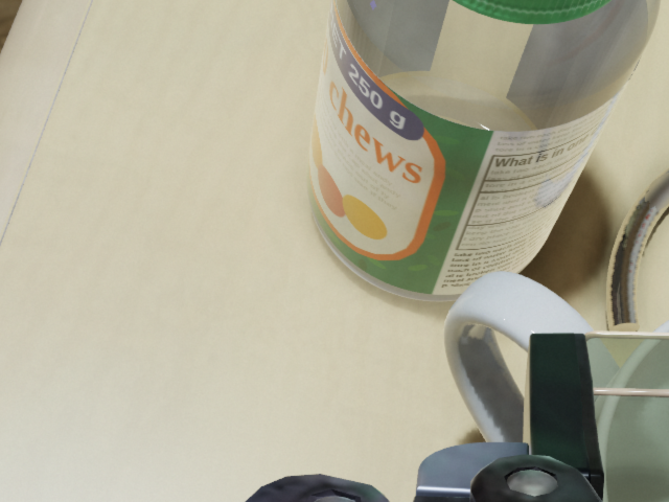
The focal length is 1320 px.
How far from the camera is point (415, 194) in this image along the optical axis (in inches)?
13.52

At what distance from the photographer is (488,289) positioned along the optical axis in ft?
0.975

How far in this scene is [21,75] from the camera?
430 mm

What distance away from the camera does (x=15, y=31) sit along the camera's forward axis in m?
0.442

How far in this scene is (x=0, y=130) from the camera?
0.421 meters

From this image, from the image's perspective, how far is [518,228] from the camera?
14.27 inches

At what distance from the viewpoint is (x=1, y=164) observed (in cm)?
41.6

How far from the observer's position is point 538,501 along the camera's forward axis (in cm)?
11.8

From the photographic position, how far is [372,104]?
323 mm
